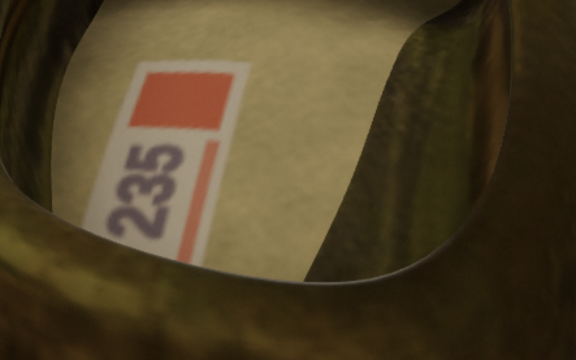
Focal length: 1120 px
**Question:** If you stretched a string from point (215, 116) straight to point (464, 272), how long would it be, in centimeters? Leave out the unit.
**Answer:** 7.3

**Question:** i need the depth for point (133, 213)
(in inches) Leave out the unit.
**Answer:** 6.1

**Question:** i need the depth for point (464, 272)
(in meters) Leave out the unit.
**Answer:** 0.099

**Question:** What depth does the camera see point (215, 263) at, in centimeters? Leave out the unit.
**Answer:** 14.8

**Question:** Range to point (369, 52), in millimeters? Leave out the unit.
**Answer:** 181

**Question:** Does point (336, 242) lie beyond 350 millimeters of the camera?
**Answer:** no

